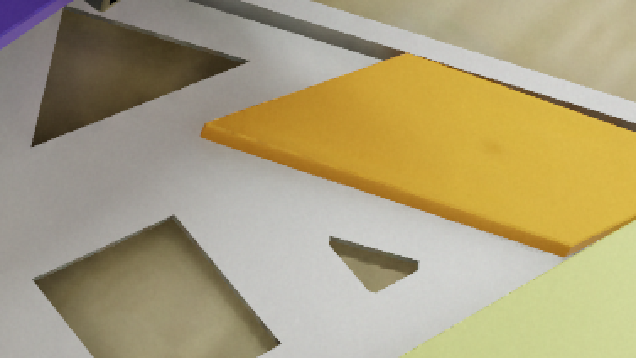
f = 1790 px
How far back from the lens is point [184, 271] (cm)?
Looks like 25 centimeters.
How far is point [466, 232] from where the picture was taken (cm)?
26 centimeters, roughly.
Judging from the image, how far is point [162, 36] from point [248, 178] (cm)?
Roughly 3 centimeters.
